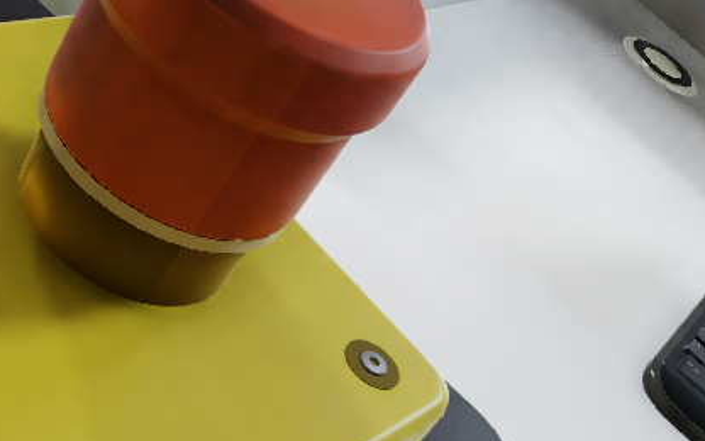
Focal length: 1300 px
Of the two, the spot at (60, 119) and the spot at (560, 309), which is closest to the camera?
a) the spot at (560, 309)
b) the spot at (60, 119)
b
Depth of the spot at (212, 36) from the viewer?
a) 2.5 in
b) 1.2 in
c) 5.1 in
c
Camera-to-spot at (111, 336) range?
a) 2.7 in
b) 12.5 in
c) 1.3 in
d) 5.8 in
d
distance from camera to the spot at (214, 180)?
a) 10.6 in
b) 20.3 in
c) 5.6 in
c
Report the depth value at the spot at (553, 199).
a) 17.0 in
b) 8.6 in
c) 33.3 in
c
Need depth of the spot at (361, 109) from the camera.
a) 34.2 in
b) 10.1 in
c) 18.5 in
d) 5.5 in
d
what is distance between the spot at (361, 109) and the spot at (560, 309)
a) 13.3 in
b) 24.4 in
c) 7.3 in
b
